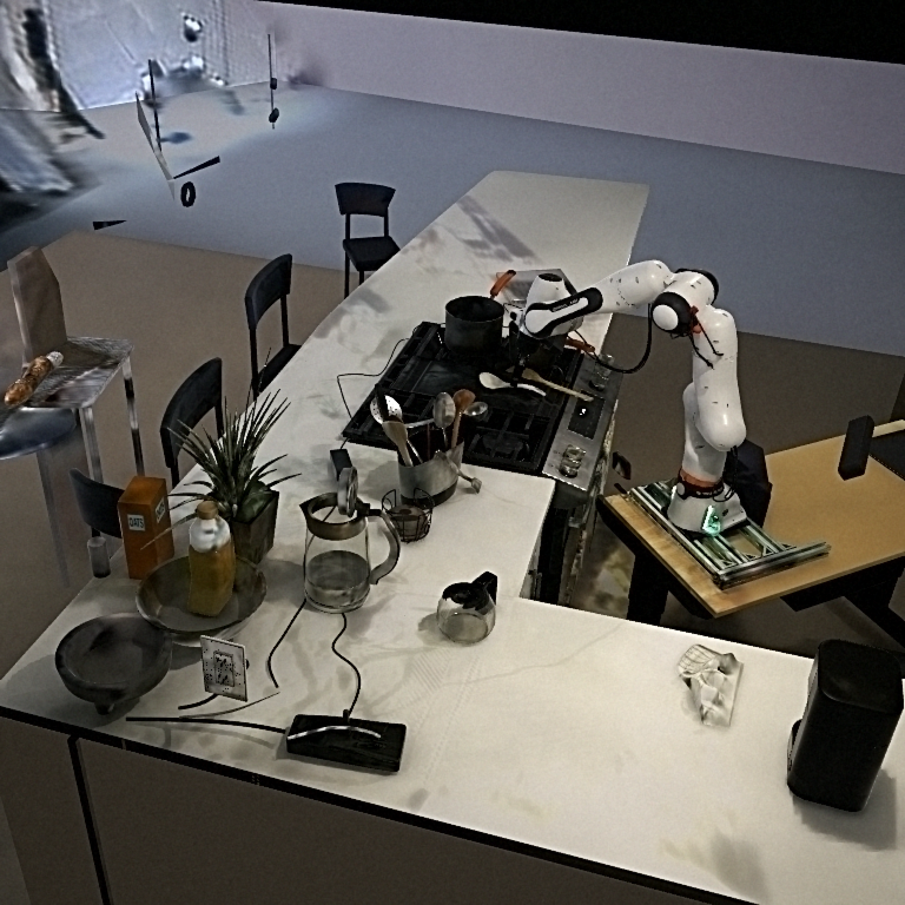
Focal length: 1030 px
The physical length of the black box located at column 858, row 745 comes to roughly 30 centimetres.
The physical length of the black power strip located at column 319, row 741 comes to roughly 22 centimetres.
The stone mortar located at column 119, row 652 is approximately 21 centimetres in width.
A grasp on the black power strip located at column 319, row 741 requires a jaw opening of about 8 centimetres.
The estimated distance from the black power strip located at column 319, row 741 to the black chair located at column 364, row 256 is 313 centimetres.
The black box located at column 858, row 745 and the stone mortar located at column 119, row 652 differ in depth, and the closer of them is the black box.
